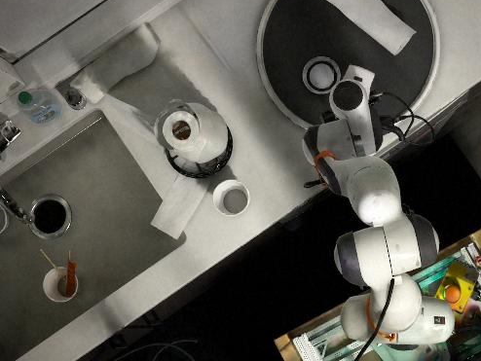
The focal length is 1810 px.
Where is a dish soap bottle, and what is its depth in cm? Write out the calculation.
Pixel: (42, 102)
Edges: (22, 113), (56, 96)
Size in pixels = sqrt((56 - 22)**2 + (113 - 96)**2) = 38 px
Actual size ~ 9.2 cm
Distance = focal length * actual size / size in pixels = 1810 * 9.2 / 38 = 438.2 cm
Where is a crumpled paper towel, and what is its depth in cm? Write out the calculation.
Pixel: (90, 84)
Edges: (106, 50), (125, 76)
Size in pixels = sqrt((125 - 106)**2 + (76 - 50)**2) = 32 px
Actual size ~ 7.8 cm
Distance = focal length * actual size / size in pixels = 1810 * 7.8 / 32 = 441.2 cm
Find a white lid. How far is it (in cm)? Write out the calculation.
Pixel: (319, 78)
Edges: (307, 88), (334, 61)
Size in pixels = sqrt((334 - 307)**2 + (88 - 61)**2) = 38 px
Actual size ~ 9.4 cm
Distance = focal length * actual size / size in pixels = 1810 * 9.4 / 38 = 447.7 cm
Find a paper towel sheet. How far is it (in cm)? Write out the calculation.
Pixel: (186, 198)
Edges: (169, 190), (197, 206)
Size in pixels = sqrt((197 - 169)**2 + (206 - 190)**2) = 32 px
Actual size ~ 8.1 cm
Distance = focal length * actual size / size in pixels = 1810 * 8.1 / 32 = 458.2 cm
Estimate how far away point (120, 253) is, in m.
4.617
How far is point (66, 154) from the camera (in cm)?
464.6
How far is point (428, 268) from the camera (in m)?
4.440
